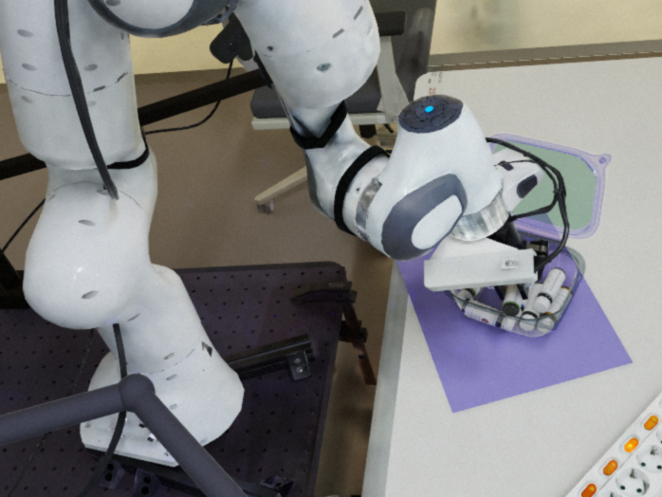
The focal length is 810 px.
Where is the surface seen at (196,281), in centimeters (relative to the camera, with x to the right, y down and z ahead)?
(-22.2, 5.5, 135.3)

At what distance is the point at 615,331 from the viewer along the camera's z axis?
1.147 meters

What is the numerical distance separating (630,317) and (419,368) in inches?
12.36

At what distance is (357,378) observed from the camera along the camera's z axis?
2.065 m

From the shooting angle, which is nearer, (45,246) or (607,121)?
(45,246)

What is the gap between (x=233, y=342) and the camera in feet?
4.057

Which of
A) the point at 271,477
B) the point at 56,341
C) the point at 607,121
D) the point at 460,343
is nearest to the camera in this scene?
the point at 271,477

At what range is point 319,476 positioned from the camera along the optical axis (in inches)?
74.33

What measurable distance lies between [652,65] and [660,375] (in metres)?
0.735

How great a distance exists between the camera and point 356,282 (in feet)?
7.554

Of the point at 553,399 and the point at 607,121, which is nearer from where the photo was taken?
the point at 553,399

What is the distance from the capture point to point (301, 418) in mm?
1110

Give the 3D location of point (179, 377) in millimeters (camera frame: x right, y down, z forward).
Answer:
(-181, 154, 976)

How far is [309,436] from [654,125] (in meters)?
0.850

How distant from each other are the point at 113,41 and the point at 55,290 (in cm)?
23.6

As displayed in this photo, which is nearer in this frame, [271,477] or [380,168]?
[380,168]

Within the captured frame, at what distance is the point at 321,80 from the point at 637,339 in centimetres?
66.6

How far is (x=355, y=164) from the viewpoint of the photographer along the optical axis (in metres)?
0.908

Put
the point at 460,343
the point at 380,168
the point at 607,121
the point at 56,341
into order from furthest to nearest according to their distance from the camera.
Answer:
the point at 607,121 > the point at 56,341 > the point at 460,343 > the point at 380,168

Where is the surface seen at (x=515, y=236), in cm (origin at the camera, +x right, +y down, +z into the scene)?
(22.9, -1.5, 100.4)

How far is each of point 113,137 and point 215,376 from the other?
1.269ft

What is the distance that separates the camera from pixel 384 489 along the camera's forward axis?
104.5 centimetres

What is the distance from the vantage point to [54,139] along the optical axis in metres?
0.729
